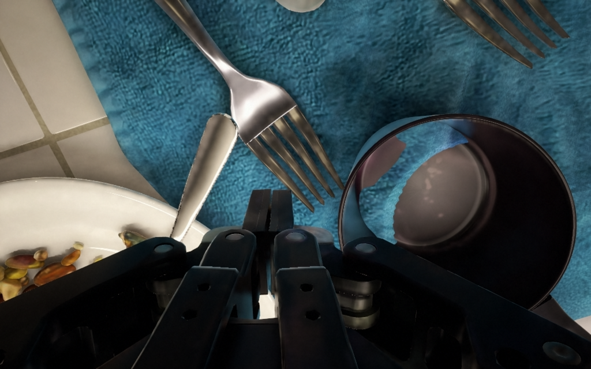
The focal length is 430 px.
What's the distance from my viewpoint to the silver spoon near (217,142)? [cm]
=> 17.5 cm
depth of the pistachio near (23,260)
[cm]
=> 21.5 cm
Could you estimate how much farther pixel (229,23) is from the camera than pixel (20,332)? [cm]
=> 10.3 cm
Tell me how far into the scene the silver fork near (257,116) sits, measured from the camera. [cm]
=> 19.6 cm
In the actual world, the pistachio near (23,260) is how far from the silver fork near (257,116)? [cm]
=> 13.7 cm
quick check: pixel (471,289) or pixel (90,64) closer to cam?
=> pixel (471,289)
